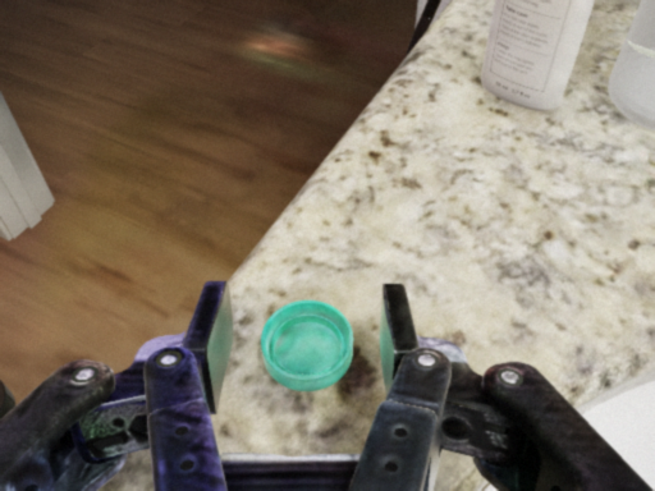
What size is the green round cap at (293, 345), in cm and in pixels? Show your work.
True size ≈ 3.0 cm
Opposite edges: (260, 345), (352, 345)
Size in pixels = 352 - 260 = 92 px
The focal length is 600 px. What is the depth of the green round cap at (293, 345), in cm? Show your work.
Depth = focal length * true size / size in pixels = 600 * 3.0 / 92 = 19.6 cm
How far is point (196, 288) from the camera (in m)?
1.272
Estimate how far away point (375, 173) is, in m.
0.264
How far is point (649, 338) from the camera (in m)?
0.209
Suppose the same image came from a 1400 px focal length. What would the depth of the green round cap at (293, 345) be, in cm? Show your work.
Depth = focal length * true size / size in pixels = 1400 * 3.0 / 92 = 45.7 cm
